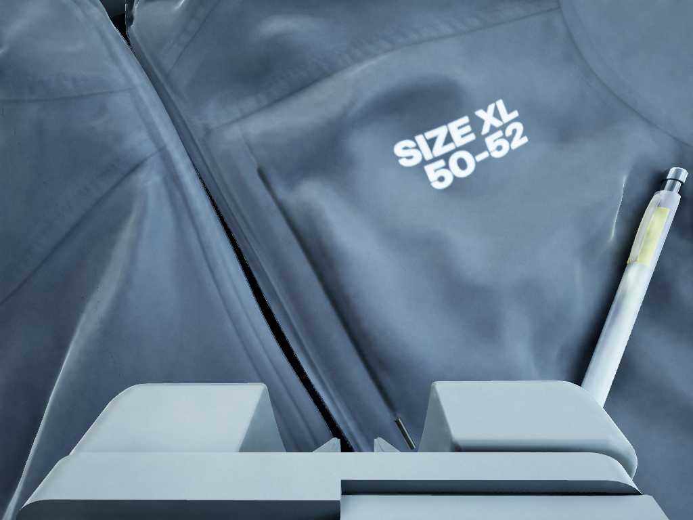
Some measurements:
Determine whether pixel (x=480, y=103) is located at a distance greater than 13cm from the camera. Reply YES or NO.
YES
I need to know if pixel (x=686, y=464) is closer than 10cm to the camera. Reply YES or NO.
NO
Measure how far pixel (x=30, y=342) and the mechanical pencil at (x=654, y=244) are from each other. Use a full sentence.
The Euclidean distance from pixel (x=30, y=342) to the mechanical pencil at (x=654, y=244) measures 26.9cm.
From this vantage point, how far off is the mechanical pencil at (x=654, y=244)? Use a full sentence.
Measured from the camera, the mechanical pencil at (x=654, y=244) is 16.5cm away.
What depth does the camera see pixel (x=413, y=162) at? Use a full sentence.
Seen from the camera, pixel (x=413, y=162) lies at a depth of 17.0cm.
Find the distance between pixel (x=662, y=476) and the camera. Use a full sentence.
Pixel (x=662, y=476) is at a depth of 16.1cm.
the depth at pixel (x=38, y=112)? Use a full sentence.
Pixel (x=38, y=112) lies at roughly 15.2cm from the camera.
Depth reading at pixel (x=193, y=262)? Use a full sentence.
The distance between the camera and pixel (x=193, y=262) comes out to 16.5cm.
